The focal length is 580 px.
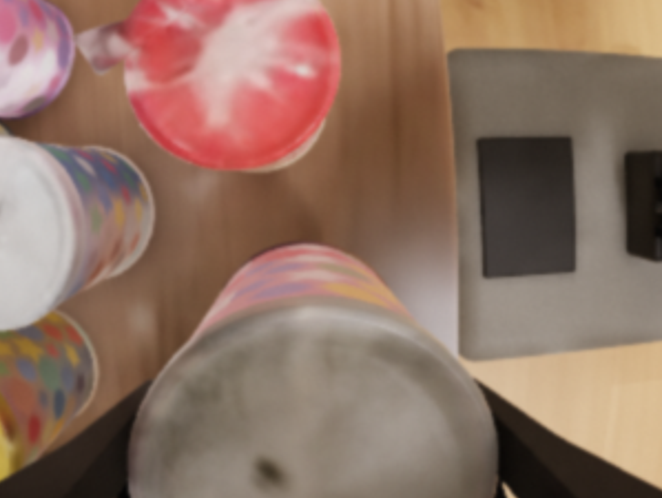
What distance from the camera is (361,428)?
8.6cm

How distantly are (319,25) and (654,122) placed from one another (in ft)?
2.731

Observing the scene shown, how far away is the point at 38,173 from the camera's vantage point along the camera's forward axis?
0.156 m

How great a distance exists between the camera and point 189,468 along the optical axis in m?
0.086

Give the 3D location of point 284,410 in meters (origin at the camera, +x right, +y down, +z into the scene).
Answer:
(-0.007, 0.025, 0.085)

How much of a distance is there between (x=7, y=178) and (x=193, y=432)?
116 mm

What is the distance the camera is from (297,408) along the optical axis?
8.5 centimetres

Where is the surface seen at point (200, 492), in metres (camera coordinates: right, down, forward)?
(-0.021, 0.040, 0.086)

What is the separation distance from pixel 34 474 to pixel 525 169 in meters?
0.803

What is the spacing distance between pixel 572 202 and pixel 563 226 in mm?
38

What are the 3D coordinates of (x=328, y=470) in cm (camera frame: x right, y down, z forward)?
(0.0, 3.5, 8.6)

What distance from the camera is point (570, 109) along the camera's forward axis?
787mm

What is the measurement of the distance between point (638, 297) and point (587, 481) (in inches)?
35.04

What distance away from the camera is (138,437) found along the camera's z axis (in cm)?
8.4

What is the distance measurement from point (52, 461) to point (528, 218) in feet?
2.622

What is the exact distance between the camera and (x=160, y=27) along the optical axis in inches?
5.84

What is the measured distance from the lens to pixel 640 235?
0.766 metres

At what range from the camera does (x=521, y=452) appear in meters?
0.080
